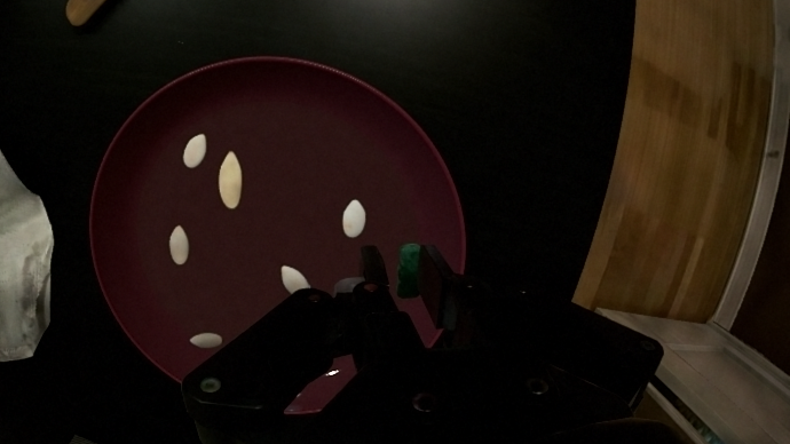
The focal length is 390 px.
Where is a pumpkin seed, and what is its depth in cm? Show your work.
Pixel: (353, 227)
Edge pixels: (351, 237), (356, 200)
Size in the image = √((356 - 351)² + (237 - 200)²) = 37 px
Real size ≈ 1.9 cm
Depth = focal length × real size / size in the image = 390 × 1.9 / 37 = 20.0 cm
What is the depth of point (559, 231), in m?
0.198
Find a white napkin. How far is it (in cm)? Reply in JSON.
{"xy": [0, 308], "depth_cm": 18.9}
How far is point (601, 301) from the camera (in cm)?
102.9
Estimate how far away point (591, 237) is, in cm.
20.1
